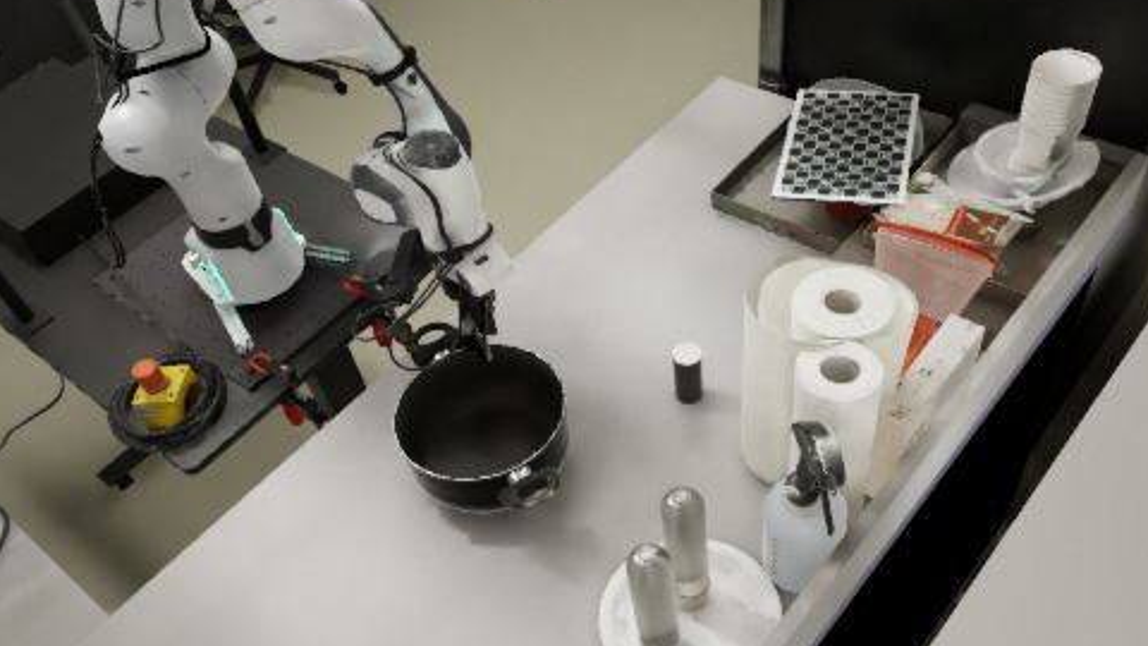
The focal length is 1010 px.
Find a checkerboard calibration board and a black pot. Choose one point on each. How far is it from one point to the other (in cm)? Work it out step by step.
Checkerboard calibration board: at (838, 130), depth ≈ 166.3 cm
Black pot: at (479, 424), depth ≈ 150.4 cm
Offset in the image plane ≈ 75.6 cm
Depth offset = 166.3 - 150.4 = 15.9 cm
Distance = √(offset in the image plane² + depth offset²) = √(75.6² + 15.9²) = 77.3 cm
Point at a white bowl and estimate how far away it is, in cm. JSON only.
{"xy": [998, 142], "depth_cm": 157.2}
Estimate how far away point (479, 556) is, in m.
1.365
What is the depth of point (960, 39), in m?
1.628
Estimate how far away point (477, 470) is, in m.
1.452
